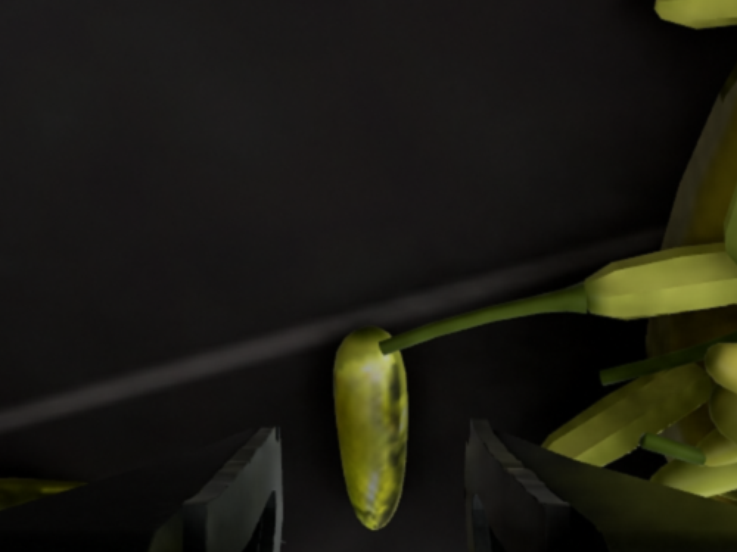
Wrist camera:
1. Please report the distance between the lens and the point at column 675, row 395.
a) 11.9 in
b) 7.1 in
c) 4.2 in
b
2. Work out which of the point at column 103, row 352 and the point at column 289, row 31 is closer to the camera.
a) the point at column 103, row 352
b) the point at column 289, row 31
b
3. Distance between the point at column 675, row 395 and the point at column 103, row 352 please
a) 7.2 in
b) 3.8 in
c) 1.0 in
d) 1.9 in
b
4. distance from camera to the point at column 336, row 343?
a) 28.0 in
b) 3.8 in
c) 14.4 in
d) 7.4 in
d
5. Depth estimate for the point at column 581, row 340, please.
a) 11.5 in
b) 18.0 in
c) 7.4 in
d) 4.7 in
c
6. i need the depth for the point at column 9, row 314
a) 4.0 in
b) 1.2 in
c) 2.2 in
d) 7.3 in
d
7. Give the depth of the point at column 182, row 206 relative to the camera.
a) 10.1 in
b) 14.8 in
c) 4.7 in
d) 6.8 in
d
8. Tell me the distance between the point at column 289, row 31 and the point at column 336, row 343.
a) 0.4 in
b) 1.2 in
c) 0.7 in
d) 2.1 in
d
